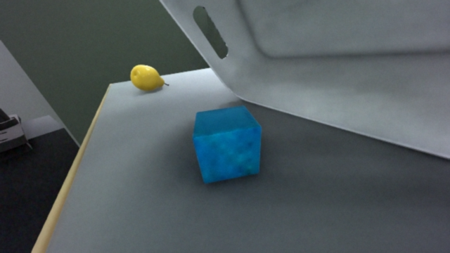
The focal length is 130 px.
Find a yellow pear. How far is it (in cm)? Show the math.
Pixel: (144, 76)
Opposite edges: (139, 88), (156, 70)
Span in the image = √((156 - 139)² + (88 - 70)²) = 25 px
True span ≈ 7.0 cm
Distance from the camera = focal length × true span / span in the image = 130 × 7.0 / 25 = 36.4 cm
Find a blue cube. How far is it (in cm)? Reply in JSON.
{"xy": [220, 140], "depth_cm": 7.8}
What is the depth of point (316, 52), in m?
0.181
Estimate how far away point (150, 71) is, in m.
0.366
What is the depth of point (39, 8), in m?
0.668
